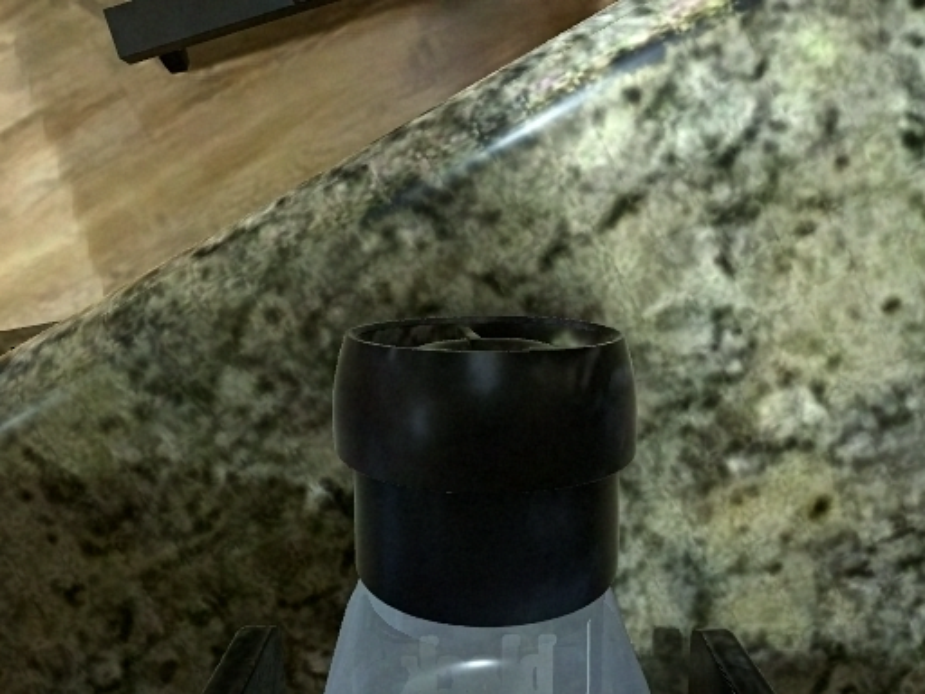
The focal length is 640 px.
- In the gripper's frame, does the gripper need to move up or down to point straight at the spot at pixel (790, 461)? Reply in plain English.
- To aim directly at the spot at pixel (790, 461), the end effector must shift, in its own frame, up.
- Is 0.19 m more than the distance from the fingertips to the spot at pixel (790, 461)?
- yes
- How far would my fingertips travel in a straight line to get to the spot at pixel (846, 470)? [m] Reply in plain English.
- Distance from the claw tips to the spot at pixel (846, 470) is estimated at 0.090 m.
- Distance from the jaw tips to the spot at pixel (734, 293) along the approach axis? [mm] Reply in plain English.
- In the pointing direction, the distance still to close between the jaws and the spot at pixel (734, 293) is 26 mm.
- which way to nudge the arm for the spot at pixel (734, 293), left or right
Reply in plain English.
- To line up with the spot at pixel (734, 293), the gripper must shift right.
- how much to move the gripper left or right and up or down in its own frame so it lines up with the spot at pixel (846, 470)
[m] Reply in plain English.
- In the tool frame, pointing the fingers straight at the spot at pixel (846, 470) calls for a shift of 0.083 m to the right and 0.026 m up.
